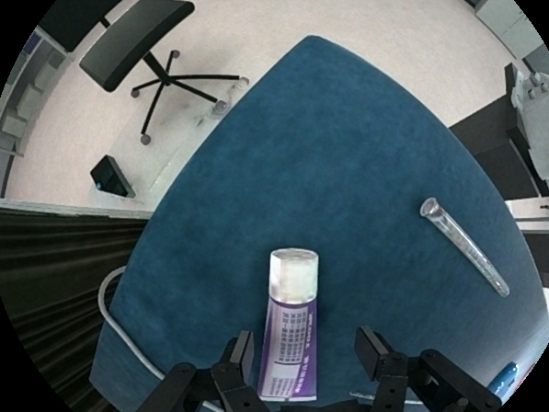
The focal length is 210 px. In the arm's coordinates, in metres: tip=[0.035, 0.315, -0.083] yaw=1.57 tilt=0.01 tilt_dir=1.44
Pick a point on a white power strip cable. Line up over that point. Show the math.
White power strip cable: at (100, 294)
Where the gripper would land: (304, 338)
Gap right in the image ≈ -0.219 m
Gap up in the image ≈ -0.008 m, ignoring height (the point only appears above the landing spot because of the viewpoint)
Image right, in the arm's axes = (cos(yaw), sin(yaw)) = (cos(1.57), sin(1.57)) = (0.001, 1.000)
Image up, in the arm's axes = (-sin(yaw), cos(yaw)) = (-1.000, 0.001)
Move = gap right · image right + gap up · image up = -0.219 · (0.001, 1.000) + (-0.008) · (-1.000, 0.001) = (0.008, -0.219) m
Target = tip + move = (0.035, 0.315) + (0.008, -0.219) = (0.043, 0.096) m
Distance to move = √(0.008² + (-0.219)²) = 0.219 m
Lined up already (within 0.02 m)? 0.219 ≥ 0.02, so no
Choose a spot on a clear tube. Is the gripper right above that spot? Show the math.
Clear tube: at (451, 229)
Where the gripper would land: (304, 338)
Gap right in the image ≈ 0.132 m
Gap up in the image ≈ 0.070 m
Image right, in the arm's axes = (cos(yaw), sin(yaw)) = (cos(1.57), sin(1.57)) = (0.001, 1.000)
Image up, in the arm's axes = (-sin(yaw), cos(yaw)) = (-1.000, 0.001)
Move = gap right · image right + gap up · image up = 0.132 · (0.001, 1.000) + 0.070 · (-1.000, 0.001) = (-0.070, 0.132) m
Target = tip + move = (0.035, 0.315) + (-0.070, 0.132) = (-0.035, 0.447) m
Distance to move = √((-0.070)² + 0.132²) = 0.149 m
Lined up (within 0.02 m)? 0.149 ≥ 0.02, so no
